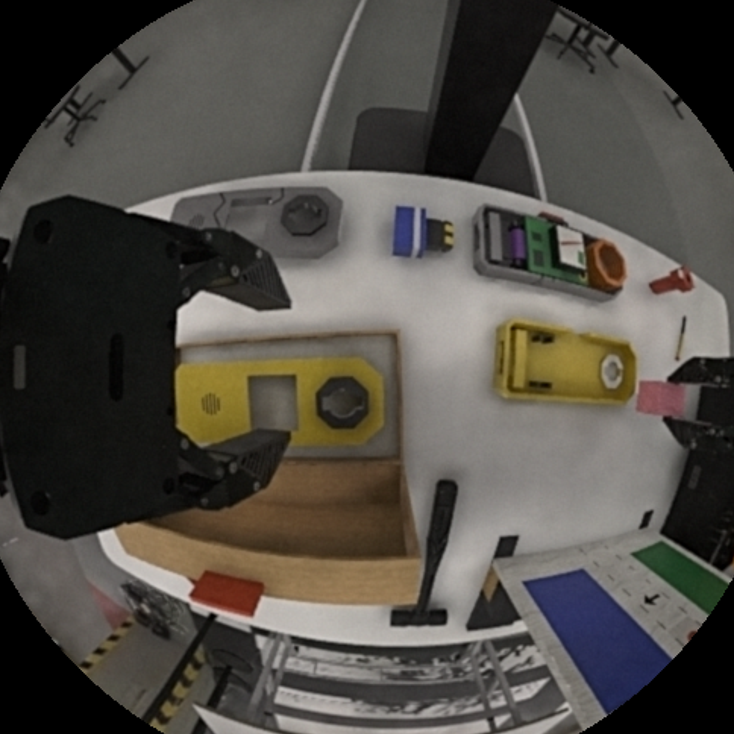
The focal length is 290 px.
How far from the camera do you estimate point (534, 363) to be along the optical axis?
250mm

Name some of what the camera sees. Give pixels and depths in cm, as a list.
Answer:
- black hammer (432,542): 23.8 cm
- cover (217,405): 22.5 cm
- battery (419,235): 23.5 cm

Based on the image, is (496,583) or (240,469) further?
(496,583)

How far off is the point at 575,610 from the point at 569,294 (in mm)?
324

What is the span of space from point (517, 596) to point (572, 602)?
0.195ft

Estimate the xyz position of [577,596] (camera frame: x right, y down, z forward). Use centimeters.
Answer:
(20.5, 22.3, 15.8)

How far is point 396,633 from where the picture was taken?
258 mm

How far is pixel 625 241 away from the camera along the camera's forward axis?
248 mm

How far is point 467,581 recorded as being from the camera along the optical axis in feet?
0.838

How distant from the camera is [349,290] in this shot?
10.30 inches

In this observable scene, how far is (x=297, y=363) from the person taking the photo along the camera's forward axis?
0.228 meters

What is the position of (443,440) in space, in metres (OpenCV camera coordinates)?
(0.072, 0.069, 0.258)

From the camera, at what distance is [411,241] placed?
0.235 metres

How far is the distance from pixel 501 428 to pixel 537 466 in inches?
2.62

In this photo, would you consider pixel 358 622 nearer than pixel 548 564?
No

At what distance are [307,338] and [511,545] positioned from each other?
314 mm

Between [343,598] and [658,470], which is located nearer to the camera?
[343,598]

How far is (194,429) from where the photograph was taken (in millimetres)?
224
